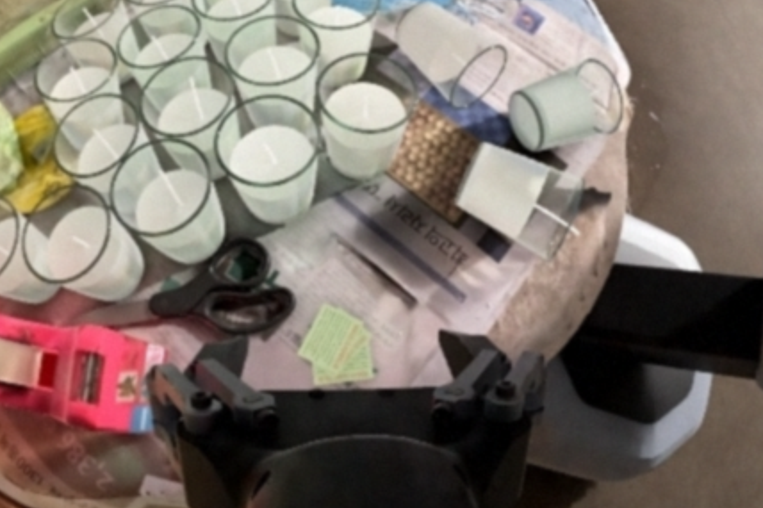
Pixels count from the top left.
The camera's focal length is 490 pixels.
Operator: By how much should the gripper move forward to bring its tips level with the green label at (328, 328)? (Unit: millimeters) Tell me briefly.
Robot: Still 109 mm.
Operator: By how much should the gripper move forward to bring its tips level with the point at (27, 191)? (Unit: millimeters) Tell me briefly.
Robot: Still 157 mm.
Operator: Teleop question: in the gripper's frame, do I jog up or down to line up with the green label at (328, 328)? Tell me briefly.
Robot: Move down.
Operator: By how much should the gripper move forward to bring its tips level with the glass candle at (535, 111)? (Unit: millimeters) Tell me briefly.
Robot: Still 140 mm.
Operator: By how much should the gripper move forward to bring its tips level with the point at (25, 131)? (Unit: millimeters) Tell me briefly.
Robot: Still 186 mm.
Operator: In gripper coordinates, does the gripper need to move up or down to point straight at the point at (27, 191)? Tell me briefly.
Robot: Move up.
